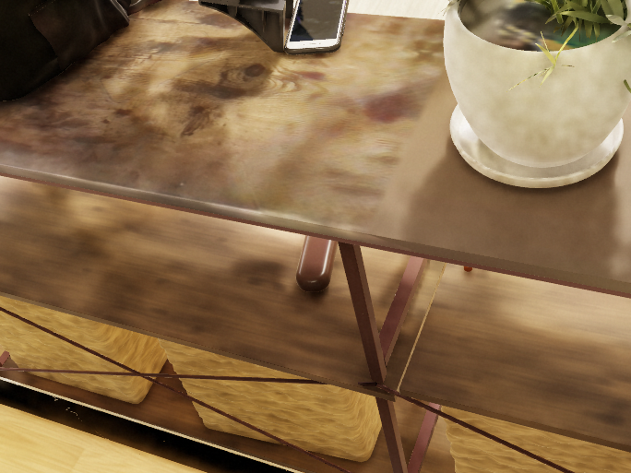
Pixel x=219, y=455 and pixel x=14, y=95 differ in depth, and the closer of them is pixel x=14, y=95.
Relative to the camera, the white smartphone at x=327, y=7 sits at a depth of 1030 millimeters.
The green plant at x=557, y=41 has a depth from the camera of 686 millimeters.
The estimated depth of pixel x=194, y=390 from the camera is 1337 millimeters.
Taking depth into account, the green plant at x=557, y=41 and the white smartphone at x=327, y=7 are 415 millimeters apart.
